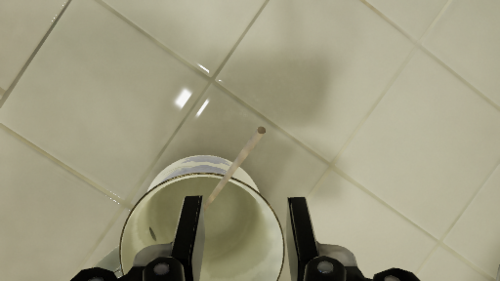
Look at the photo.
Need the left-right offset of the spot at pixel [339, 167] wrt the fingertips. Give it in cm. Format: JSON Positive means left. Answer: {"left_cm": -7.0}
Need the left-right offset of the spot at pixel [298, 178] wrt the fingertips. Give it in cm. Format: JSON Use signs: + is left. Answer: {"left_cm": -3.9}
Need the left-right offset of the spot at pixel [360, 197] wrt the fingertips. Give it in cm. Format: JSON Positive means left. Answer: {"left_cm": -8.8}
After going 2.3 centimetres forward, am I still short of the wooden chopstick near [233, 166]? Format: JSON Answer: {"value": true}
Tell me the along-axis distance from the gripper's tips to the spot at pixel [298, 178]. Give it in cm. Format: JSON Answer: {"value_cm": 16.0}
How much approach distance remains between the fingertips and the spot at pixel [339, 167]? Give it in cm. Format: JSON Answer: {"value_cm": 16.6}
